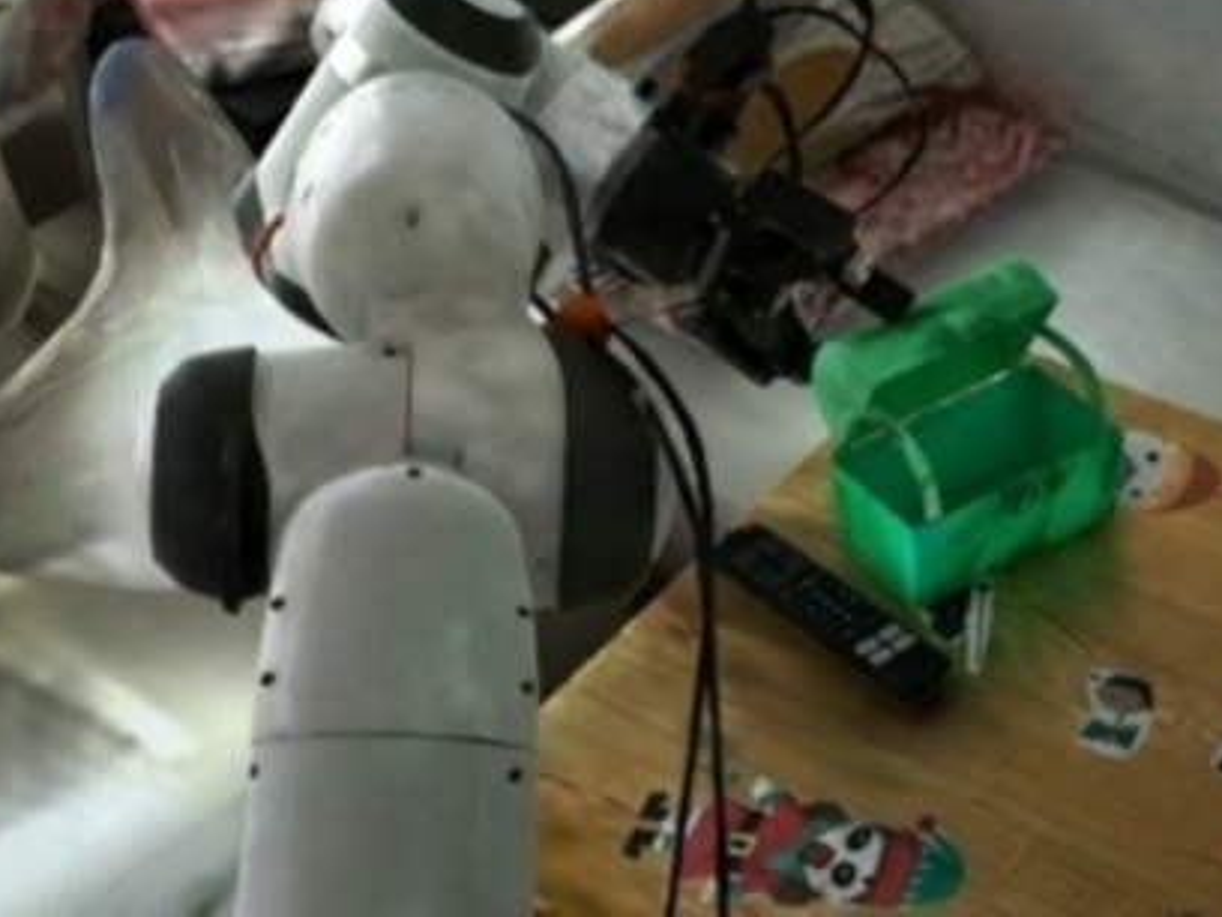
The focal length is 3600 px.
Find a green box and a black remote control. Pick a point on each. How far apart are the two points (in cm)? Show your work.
Green box: at (1031, 492), depth ~ 186.8 cm
Black remote control: at (786, 582), depth ~ 186.4 cm
Gap across the image ~ 13.6 cm
Depth gap = 186.8 - 186.4 = 0.4 cm
Total distance = sqrt(gap across the image**2 + depth gap**2) = sqrt(13.6**2 + 0.4**2) = 13.6 cm
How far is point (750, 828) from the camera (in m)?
1.75
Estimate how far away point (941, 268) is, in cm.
299.6
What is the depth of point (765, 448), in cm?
282.6
